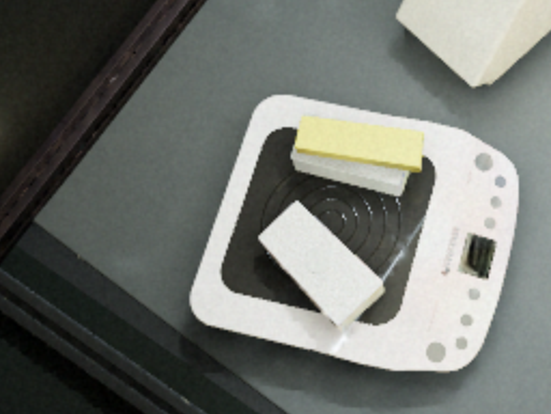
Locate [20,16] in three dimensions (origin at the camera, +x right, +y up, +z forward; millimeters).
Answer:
(-147, 111, 528)

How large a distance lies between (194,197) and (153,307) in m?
0.078

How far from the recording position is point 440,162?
20.94 inches

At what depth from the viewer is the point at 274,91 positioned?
0.604 m

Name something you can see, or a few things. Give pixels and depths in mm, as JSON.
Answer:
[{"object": "yellow block", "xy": [386, 149], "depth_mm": 508}]

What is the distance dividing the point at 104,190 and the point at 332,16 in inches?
7.87

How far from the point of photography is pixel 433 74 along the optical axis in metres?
0.588

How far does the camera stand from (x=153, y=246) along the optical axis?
0.581m

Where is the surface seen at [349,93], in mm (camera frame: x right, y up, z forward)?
(52, 78, 594)

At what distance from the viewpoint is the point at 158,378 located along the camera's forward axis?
553mm

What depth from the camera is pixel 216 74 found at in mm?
616

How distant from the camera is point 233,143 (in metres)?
0.596

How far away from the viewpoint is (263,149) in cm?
55.5
